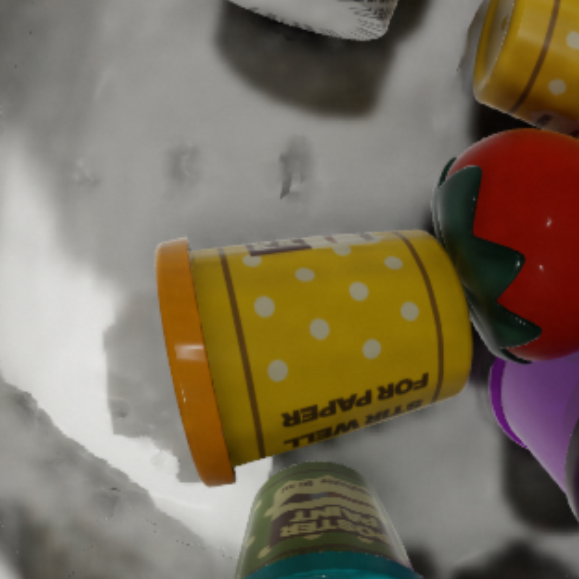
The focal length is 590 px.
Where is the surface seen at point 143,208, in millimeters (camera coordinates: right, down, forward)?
(-34, -19, 135)

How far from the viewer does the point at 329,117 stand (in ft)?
0.428

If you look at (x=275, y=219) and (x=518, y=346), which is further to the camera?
(x=275, y=219)

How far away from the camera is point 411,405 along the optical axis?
111 millimetres

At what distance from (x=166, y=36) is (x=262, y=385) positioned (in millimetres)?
84

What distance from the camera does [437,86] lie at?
0.127 meters

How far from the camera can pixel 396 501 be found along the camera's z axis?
15.3 cm

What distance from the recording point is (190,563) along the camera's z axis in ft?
0.471

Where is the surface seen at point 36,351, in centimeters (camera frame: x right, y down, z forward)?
(-6.6, 1.5, 14.2)

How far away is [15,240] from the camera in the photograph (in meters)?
0.131

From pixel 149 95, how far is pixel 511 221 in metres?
0.085

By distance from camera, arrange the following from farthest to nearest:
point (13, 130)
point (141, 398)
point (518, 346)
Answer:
point (141, 398) → point (13, 130) → point (518, 346)

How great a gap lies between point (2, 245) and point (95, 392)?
4.5 centimetres

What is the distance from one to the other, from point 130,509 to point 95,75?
114 millimetres

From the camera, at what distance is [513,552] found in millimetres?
151

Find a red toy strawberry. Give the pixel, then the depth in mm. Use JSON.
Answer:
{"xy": [550, 244], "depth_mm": 92}

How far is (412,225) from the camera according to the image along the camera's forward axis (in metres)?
0.134
